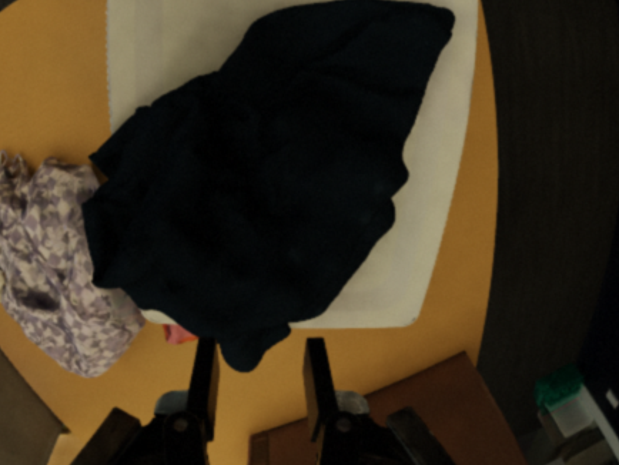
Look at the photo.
With respect to the gripper tips, the lateral displacement of the surface at (455, 139) is 5.9 in right.
The gap between the jaw tips and the dark blue shirt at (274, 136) is about 4.8 in.
Relative to my fingers, the purple patterned cloth at pixel (23, 247) is on my left.
The off-center distance of the surface at (347, 107) from the gripper centerline is 2.3 in right.
The along-axis distance from the fingertips to the purple patterned cloth at pixel (23, 247) works out to 8.1 in.
